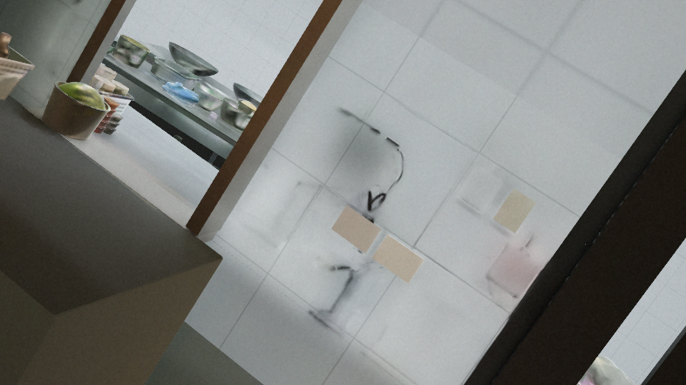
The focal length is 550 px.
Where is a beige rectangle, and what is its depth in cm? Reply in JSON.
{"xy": [397, 263], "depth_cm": 147.4}
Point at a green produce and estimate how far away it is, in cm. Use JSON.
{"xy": [86, 93], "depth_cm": 157.2}
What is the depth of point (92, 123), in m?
1.60
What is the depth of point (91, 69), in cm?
167.9
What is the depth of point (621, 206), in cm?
133.8
